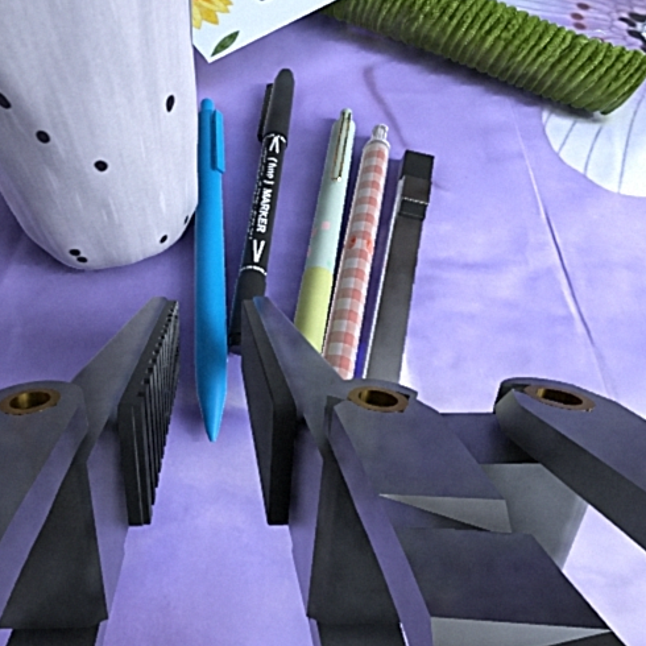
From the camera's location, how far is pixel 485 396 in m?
0.14

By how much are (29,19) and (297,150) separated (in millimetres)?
123

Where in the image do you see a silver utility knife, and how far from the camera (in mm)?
(385,318), 144 mm

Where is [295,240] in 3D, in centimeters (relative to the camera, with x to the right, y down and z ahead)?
(-1.6, -2.9, 15.8)

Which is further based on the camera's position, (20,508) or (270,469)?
(270,469)

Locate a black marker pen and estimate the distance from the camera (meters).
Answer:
[263, 236], 0.142 meters

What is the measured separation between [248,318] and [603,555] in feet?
0.38

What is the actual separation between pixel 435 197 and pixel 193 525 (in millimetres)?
153

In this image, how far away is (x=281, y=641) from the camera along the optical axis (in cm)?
9.3

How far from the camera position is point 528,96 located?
0.764 feet

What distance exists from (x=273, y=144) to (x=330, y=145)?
25 mm

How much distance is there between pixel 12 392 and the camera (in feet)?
0.12

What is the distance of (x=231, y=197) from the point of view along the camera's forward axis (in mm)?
161

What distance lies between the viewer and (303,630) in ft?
0.32

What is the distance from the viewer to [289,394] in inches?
2.20

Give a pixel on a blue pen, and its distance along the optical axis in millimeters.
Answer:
[214,284], 129 millimeters

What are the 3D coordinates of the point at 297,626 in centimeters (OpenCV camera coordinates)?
(-0.9, 7.7, 9.6)

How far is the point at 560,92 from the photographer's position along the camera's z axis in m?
0.22
